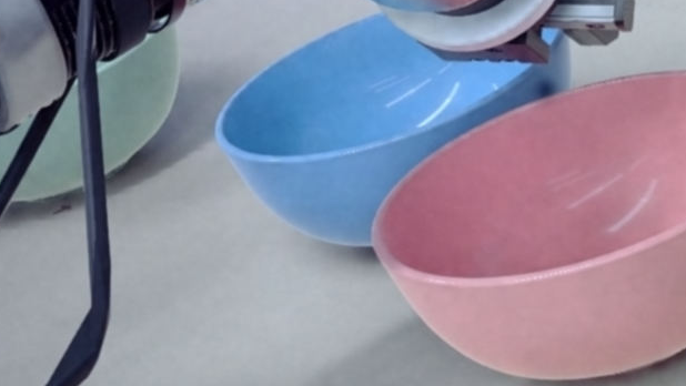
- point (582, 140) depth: 79.8 centimeters.
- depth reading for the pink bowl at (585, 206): 79.9 centimeters.
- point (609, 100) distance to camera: 79.2 centimeters.
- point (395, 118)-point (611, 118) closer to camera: Point (611, 118).
